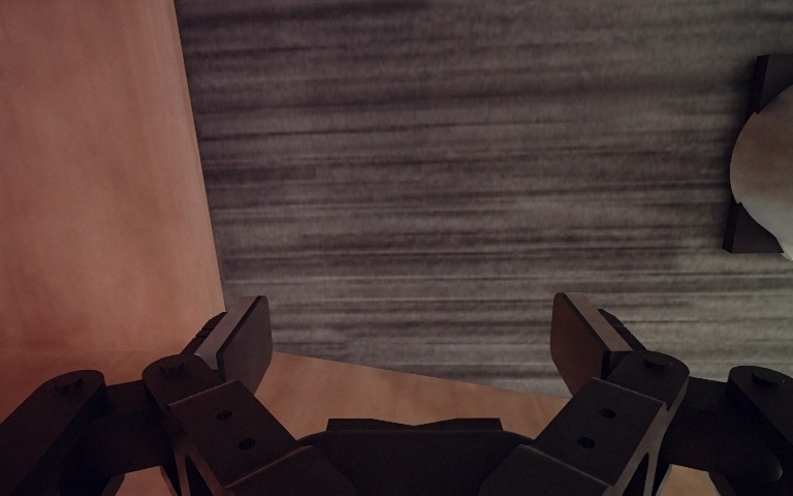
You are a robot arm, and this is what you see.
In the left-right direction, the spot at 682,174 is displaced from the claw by 25.1 cm to the right.
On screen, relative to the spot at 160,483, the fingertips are higher.
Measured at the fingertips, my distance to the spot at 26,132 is 43.7 cm.
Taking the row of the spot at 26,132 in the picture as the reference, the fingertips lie below it.
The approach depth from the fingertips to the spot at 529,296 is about 31.8 cm.
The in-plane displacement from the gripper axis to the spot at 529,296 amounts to 12.4 cm to the right and 12.8 cm down.
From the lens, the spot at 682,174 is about 44.6 cm away.
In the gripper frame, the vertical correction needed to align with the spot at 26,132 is 3.4 cm up.
